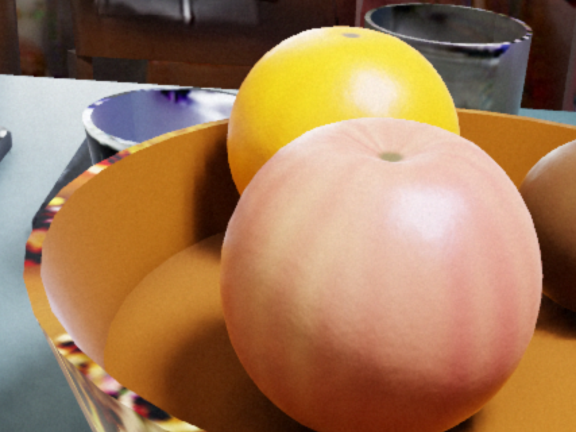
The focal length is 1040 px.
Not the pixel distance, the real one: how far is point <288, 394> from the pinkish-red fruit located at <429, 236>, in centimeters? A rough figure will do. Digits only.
5
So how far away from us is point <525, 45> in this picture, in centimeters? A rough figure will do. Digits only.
58
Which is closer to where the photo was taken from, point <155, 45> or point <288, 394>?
point <288, 394>
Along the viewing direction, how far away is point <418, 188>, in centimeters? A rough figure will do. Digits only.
23
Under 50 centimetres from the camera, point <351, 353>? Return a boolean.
True
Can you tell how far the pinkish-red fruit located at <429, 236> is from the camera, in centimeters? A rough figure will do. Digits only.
22
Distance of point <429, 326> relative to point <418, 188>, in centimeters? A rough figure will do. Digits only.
3
